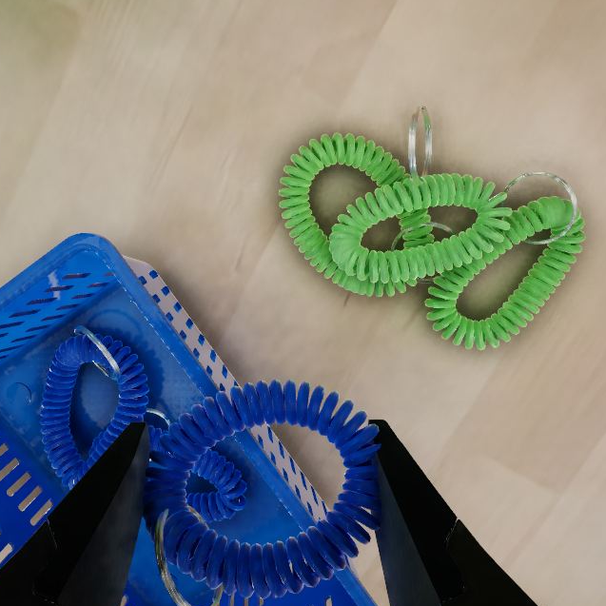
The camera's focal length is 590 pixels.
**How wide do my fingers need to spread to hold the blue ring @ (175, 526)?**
That'd be about 5.3 cm.

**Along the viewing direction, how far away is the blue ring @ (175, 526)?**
Depth: 12.9 cm.

